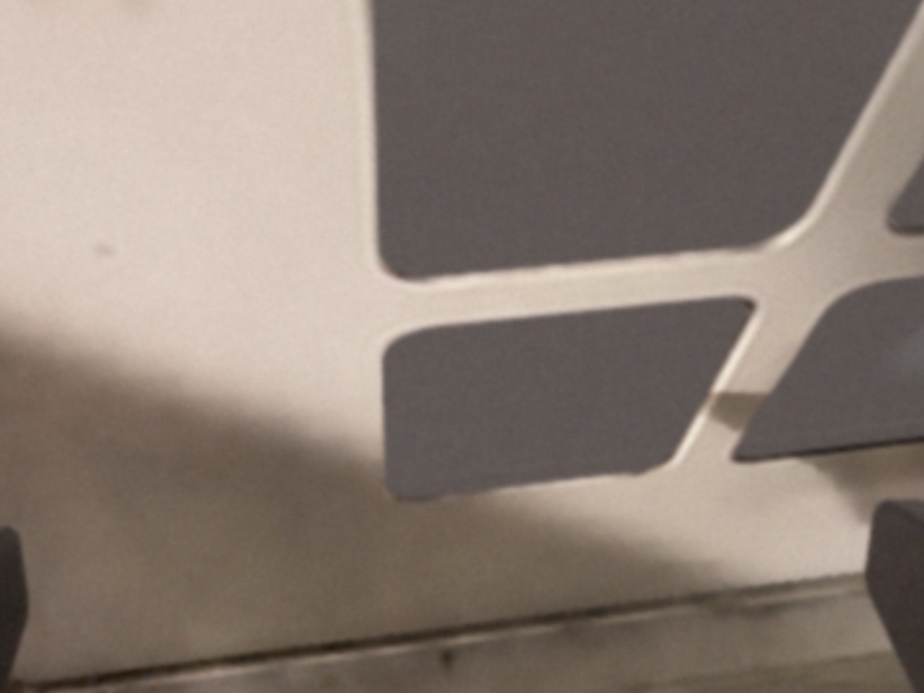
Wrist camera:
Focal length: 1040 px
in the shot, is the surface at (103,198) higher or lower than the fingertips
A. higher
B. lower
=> A
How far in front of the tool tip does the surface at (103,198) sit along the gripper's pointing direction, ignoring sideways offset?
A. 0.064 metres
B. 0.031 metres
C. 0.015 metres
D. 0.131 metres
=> A
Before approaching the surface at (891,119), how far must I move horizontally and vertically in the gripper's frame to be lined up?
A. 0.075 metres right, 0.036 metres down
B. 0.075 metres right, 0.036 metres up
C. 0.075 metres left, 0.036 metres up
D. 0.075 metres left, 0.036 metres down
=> B
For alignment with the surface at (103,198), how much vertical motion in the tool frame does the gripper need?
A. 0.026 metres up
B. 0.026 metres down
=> A
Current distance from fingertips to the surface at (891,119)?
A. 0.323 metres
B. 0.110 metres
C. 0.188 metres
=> B
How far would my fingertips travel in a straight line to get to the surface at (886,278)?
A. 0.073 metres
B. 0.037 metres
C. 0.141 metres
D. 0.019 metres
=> C
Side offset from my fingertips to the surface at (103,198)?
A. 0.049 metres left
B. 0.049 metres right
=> A
